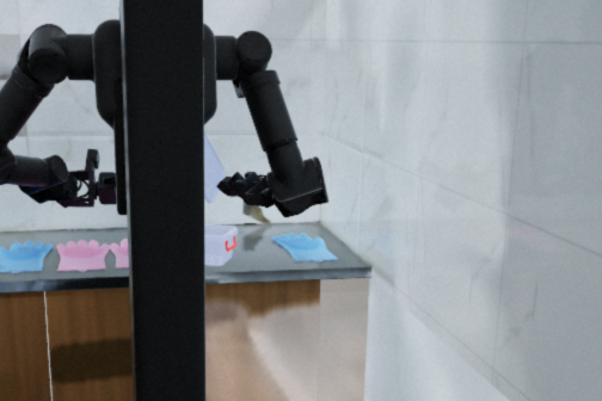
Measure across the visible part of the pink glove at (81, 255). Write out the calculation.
Real size ≈ 12.6 cm
Edge pixels: (59, 255), (104, 255)
Size in pixels = 104 - 59 = 45 px
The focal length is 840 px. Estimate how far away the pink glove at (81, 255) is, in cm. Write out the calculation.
Depth = focal length * real size / size in pixels = 840 * 12.6 / 45 = 235.2 cm
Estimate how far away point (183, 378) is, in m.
1.779
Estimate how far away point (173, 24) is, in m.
1.573
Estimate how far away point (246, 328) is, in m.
2.333
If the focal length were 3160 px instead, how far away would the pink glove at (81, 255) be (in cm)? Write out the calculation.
Depth = focal length * real size / size in pixels = 3160 * 12.6 / 45 = 884.8 cm
